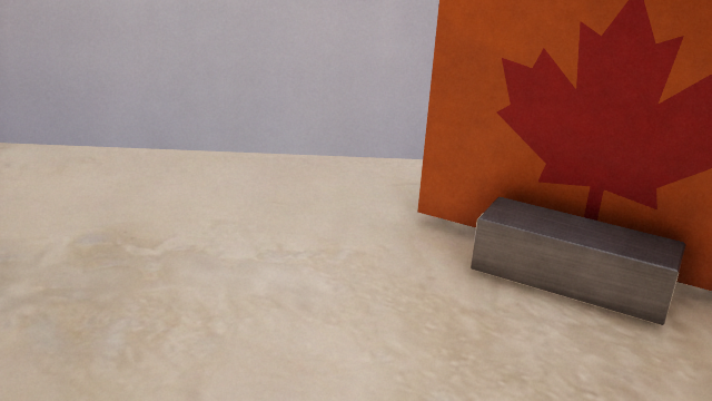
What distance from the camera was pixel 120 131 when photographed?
0.408 m

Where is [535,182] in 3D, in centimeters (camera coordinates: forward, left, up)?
(28.2, -6.9, 0.7)

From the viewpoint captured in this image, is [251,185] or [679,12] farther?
[251,185]

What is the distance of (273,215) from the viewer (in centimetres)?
31.1

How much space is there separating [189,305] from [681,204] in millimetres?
175

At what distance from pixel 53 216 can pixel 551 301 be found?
7.81 inches

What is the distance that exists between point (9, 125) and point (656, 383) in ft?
1.149

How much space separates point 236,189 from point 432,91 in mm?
103

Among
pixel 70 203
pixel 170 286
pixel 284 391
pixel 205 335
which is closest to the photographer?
pixel 284 391

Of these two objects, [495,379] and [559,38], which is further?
[559,38]

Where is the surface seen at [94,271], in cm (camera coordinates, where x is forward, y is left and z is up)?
(26.1, 9.3, -2.5)

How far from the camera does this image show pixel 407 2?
1.263 feet

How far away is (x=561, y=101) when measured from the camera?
0.877 ft

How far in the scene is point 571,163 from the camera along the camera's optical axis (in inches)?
10.76

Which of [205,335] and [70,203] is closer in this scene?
[205,335]

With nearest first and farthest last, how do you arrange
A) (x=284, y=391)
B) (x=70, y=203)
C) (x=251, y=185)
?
(x=284, y=391) → (x=70, y=203) → (x=251, y=185)

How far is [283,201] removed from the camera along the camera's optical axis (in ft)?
1.068

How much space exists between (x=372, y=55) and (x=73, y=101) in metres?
0.165

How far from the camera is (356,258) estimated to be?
28.1 centimetres

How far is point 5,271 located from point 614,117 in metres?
0.222

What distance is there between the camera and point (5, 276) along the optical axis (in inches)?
10.00

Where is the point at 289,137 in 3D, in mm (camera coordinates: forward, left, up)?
(413, 37, 35)

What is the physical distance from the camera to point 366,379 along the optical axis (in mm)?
214
